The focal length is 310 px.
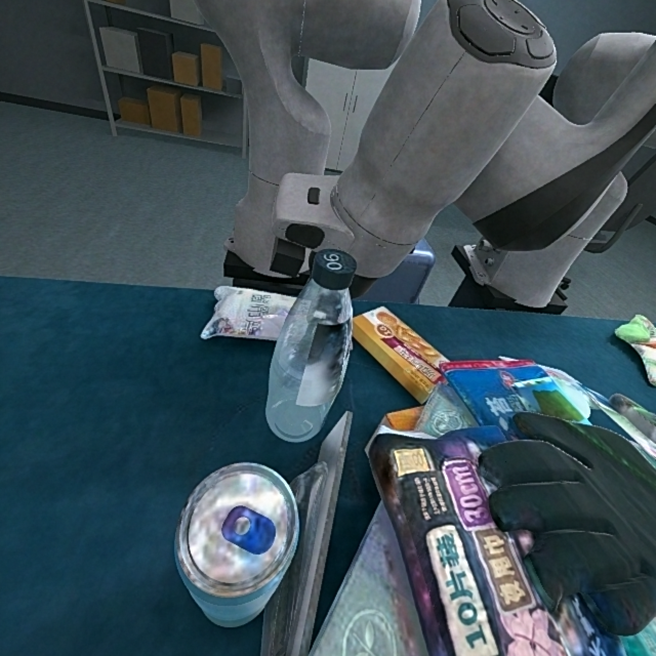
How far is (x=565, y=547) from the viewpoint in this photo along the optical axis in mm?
189

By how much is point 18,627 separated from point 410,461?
0.913 feet

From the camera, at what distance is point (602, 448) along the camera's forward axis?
266 millimetres

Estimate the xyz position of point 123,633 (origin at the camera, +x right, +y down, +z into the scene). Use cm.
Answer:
(-13.8, 20.6, 21.1)

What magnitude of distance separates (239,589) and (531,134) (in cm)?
32.8

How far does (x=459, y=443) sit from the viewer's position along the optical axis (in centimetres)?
23.6

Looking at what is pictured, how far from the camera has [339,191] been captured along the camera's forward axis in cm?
24.9

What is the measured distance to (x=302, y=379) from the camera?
250 mm

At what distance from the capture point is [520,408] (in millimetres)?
295

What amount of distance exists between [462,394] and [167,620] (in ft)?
0.954

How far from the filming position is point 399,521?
198 mm

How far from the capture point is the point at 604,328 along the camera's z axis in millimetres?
644

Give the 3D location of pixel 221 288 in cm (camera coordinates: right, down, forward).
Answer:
(-15.1, -5.6, 44.7)

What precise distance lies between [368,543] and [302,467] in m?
0.125

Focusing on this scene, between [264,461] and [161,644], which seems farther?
[264,461]

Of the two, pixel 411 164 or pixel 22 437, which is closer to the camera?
pixel 411 164

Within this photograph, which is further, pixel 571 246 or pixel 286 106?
pixel 571 246
